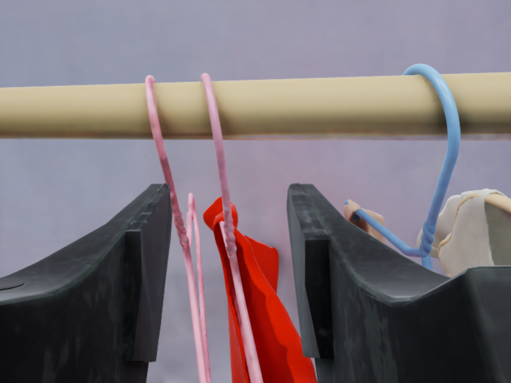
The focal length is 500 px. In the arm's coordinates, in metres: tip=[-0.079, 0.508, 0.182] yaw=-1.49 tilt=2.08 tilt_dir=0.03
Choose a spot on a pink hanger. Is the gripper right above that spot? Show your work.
Pink hanger: at (159, 145)
Spot straight below the gripper: below the image
Gap right in the image: about -0.045 m
Gap up in the image: about 0.107 m
Image right, in the arm's axes = (cos(yaw), sin(yaw)) = (cos(-1.49), sin(-1.49)) = (0.081, -0.997)
Image up, in the arm's axes = (-sin(yaw), cos(yaw)) = (0.997, 0.081)
Move = gap right * image right + gap up * image up = -0.045 * (0.081, -0.997) + 0.107 * (0.997, 0.081) = (0.103, 0.054) m
New position = tip + move = (-0.079, 0.508) + (0.103, 0.054) = (0.024, 0.562) m
Distance to move = sqrt(0.103^2 + 0.054^2) = 0.116 m
Lined up (within 0.02 m)? 0.116 >= 0.02, so no
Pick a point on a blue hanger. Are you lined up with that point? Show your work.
Blue hanger: at (428, 223)
Spot straight below the gripper: below the image
Gap right in the image: about 0.087 m
Gap up in the image: about 0.086 m
Image right, in the arm's axes = (cos(yaw), sin(yaw)) = (cos(-1.49), sin(-1.49)) = (0.081, -0.997)
Image up, in the arm's axes = (-sin(yaw), cos(yaw)) = (0.997, 0.081)
Move = gap right * image right + gap up * image up = 0.087 * (0.081, -0.997) + 0.086 * (0.997, 0.081) = (0.093, -0.080) m
New position = tip + move = (-0.079, 0.508) + (0.093, -0.080) = (0.014, 0.428) m
Distance to move = sqrt(0.093^2 + (-0.080)^2) = 0.123 m
Lined up (within 0.02 m)? 0.123 >= 0.02, so no
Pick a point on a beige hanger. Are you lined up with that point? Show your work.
Beige hanger: at (497, 198)
Spot straight below the gripper: below the image
Gap right in the image: about 0.152 m
Gap up in the image: about 0.150 m
Image right, in the arm's axes = (cos(yaw), sin(yaw)) = (cos(-1.49), sin(-1.49)) = (0.081, -0.997)
Image up, in the arm's axes = (-sin(yaw), cos(yaw)) = (0.997, 0.081)
Move = gap right * image right + gap up * image up = 0.152 * (0.081, -0.997) + 0.150 * (0.997, 0.081) = (0.162, -0.139) m
New position = tip + move = (-0.079, 0.508) + (0.162, -0.139) = (0.083, 0.369) m
Distance to move = sqrt(0.162^2 + (-0.139)^2) = 0.213 m
Lined up (within 0.02 m)? 0.213 >= 0.02, so no
